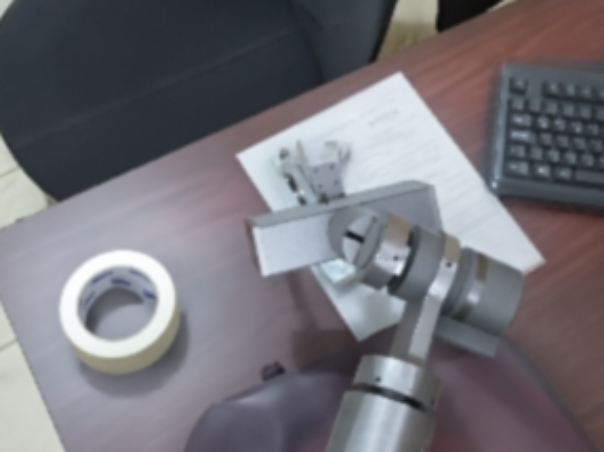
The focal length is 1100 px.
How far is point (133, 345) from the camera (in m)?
1.05
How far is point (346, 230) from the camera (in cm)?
87.5
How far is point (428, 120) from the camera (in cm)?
127.0
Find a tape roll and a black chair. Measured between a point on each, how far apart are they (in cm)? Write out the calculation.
Tape roll: at (146, 270), depth ≈ 109.3 cm
Black chair: at (114, 78), depth ≈ 159.2 cm
Difference in the image plane ≈ 24.7 cm
Depth difference = 159.2 − 109.3 = 49.9 cm
Distance = √(difference in the image plane² + depth difference²) = √(24.7² + 49.9²) = 55.7 cm
